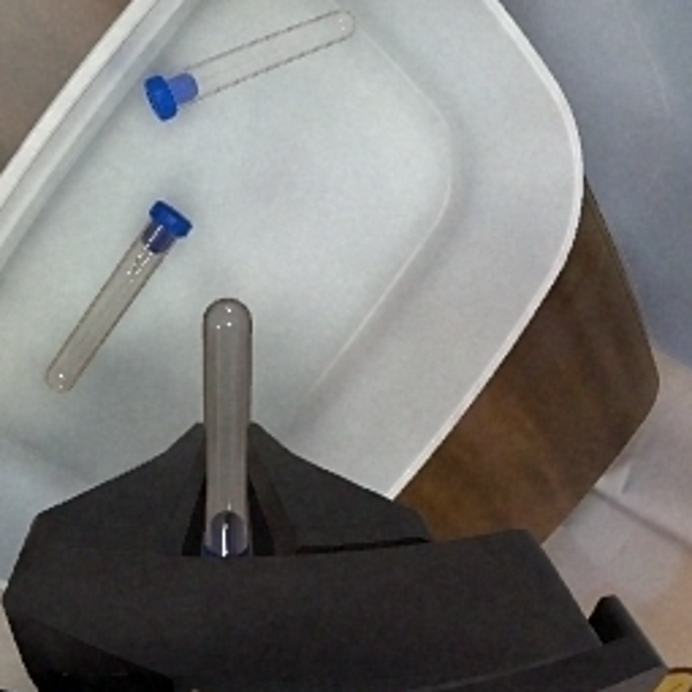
Tell me the distance from the viewpoint to the point at column 207, row 283. A rough figure will do. 8 inches
Tell me the distance from the viewpoint to the blue capped test tube at column 343, row 25. A rough figure will do. 7 inches
Tell me the distance from the viewpoint to the point at column 291, row 169. A rough figure will do. 8 inches
Tell me the distance from the viewpoint to the point at column 484, row 264. A rough figure will do. 8 inches
